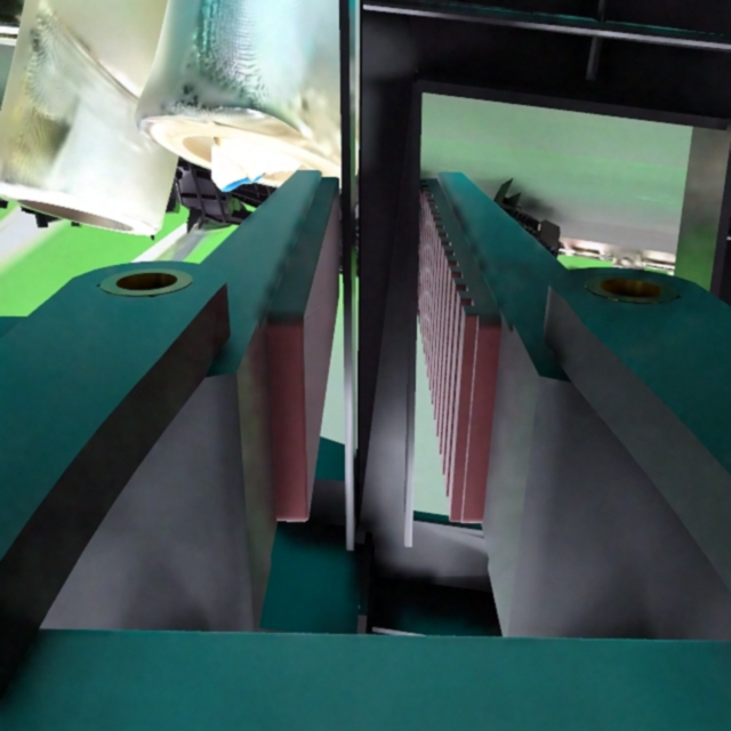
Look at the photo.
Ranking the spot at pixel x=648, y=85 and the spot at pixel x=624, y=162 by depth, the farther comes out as the spot at pixel x=624, y=162.
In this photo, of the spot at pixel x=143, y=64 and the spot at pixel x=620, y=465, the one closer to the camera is the spot at pixel x=620, y=465.
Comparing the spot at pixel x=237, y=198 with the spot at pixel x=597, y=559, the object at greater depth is the spot at pixel x=237, y=198.
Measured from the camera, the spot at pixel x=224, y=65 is 34.4 centimetres away.
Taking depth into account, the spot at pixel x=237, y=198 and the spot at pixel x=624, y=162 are 49.8 centimetres apart.
